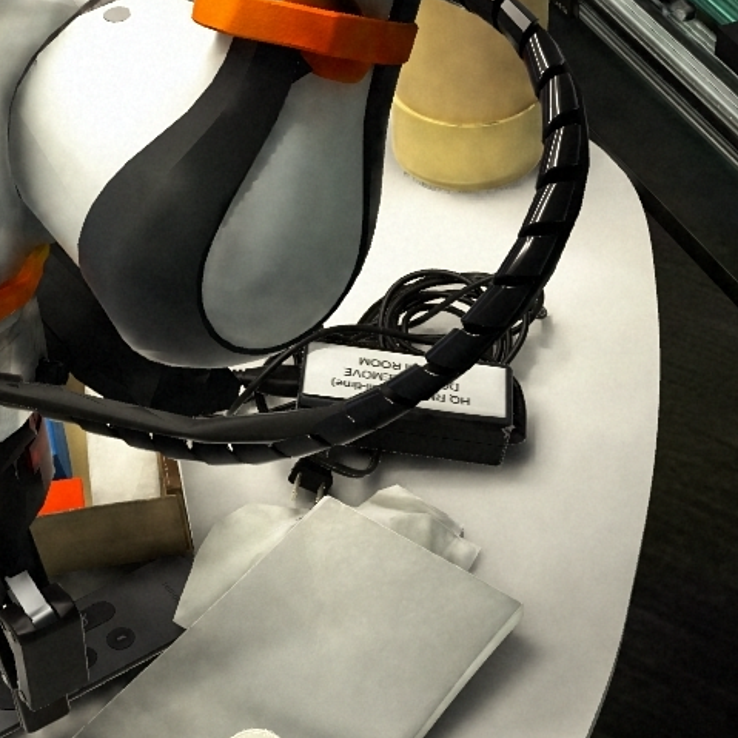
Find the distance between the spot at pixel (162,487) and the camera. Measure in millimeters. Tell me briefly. It's about 891 millimeters away.
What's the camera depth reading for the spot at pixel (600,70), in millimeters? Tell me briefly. Roughly 1151 millimeters from the viewpoint.
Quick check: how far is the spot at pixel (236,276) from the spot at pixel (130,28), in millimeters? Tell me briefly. Around 100 millimeters, point to point.
